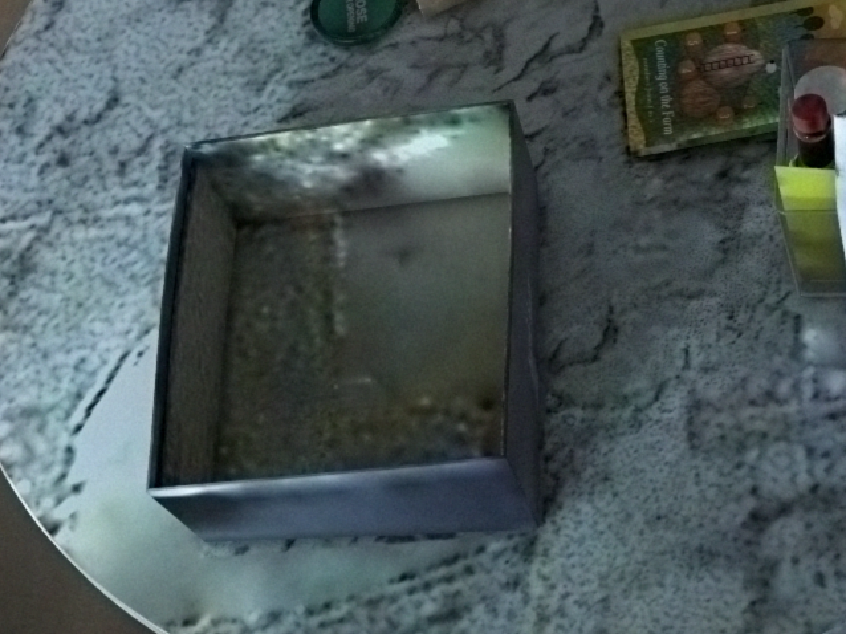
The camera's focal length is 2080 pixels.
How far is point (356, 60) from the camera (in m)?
1.826
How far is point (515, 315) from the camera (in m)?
1.513
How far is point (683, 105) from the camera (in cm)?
167.6
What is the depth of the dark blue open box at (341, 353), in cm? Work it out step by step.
True size ≈ 32.9 cm
Edges: (334, 122), (348, 537)
Apparent size = √((348 − 334)² + (537 − 122)²) = 415 px
Depth = focal length × true size ÷ apparent size = 2080 × 32.9 ÷ 415 = 164.9 cm
